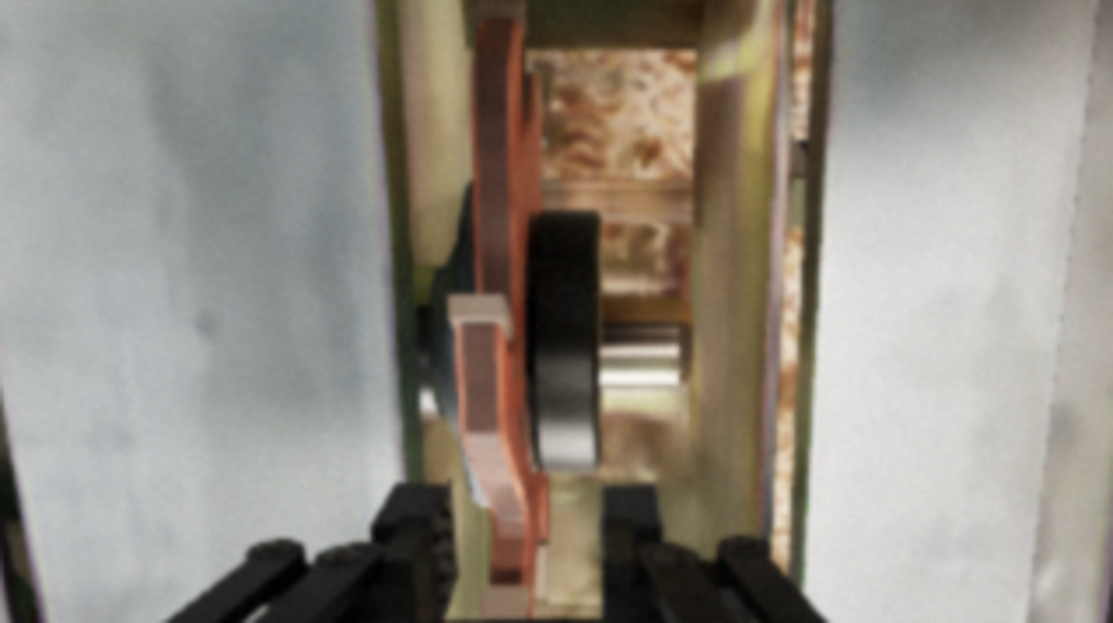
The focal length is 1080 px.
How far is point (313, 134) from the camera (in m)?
0.22
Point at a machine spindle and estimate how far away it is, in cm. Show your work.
Position in the image: (663, 330)
Edges: (647, 294), (647, 388)
Span in the image = 388 − 294 = 94 px
Actual span ≈ 2.4 cm
Distance = focal length × actual span ÷ span in the image = 1080 × 2.4 ÷ 94 = 27.6 cm
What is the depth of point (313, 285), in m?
0.23
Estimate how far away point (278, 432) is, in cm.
23.4
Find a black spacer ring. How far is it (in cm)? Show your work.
Position in the image: (561, 232)
Edges: (565, 210), (565, 472)
Span in the image = 472 − 210 = 262 px
Actual span ≈ 6.4 cm
Distance = focal length × actual span ÷ span in the image = 1080 × 6.4 ÷ 262 = 26.4 cm
